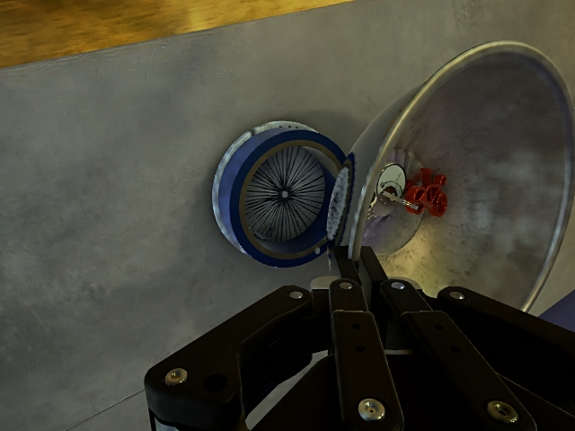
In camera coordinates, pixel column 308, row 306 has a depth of 11.5 centimeters.
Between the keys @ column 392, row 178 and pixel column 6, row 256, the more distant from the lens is the keys @ column 392, row 178.
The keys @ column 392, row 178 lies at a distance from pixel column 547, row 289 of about 41.7 centimeters.
